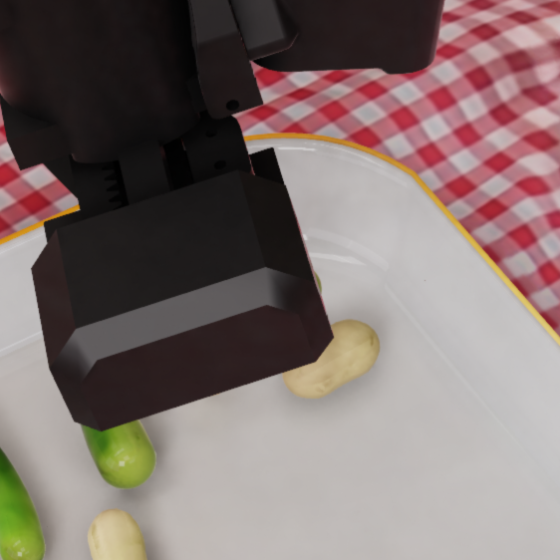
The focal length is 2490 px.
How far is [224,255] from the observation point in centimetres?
54.7

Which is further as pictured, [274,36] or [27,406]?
[27,406]

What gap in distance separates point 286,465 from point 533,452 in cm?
6.9

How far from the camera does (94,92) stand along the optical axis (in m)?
0.58

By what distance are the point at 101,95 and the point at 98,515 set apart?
14.3 centimetres

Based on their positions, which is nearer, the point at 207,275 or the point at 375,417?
the point at 207,275

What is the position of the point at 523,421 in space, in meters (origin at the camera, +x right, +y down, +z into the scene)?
(0.068, 0.040, 0.695)

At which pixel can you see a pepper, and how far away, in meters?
(13, 526), 0.668 meters

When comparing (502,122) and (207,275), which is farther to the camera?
(502,122)

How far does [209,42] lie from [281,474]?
164 mm

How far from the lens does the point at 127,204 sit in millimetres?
594

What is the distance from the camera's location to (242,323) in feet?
1.78

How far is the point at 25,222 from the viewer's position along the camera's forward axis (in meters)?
0.77

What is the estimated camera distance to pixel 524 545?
2.215 ft

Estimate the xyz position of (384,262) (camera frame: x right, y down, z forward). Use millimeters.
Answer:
(31, -5, 736)

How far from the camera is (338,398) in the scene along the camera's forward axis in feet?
2.33

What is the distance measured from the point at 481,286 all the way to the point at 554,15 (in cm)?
14.9

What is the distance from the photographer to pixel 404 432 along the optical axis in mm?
701
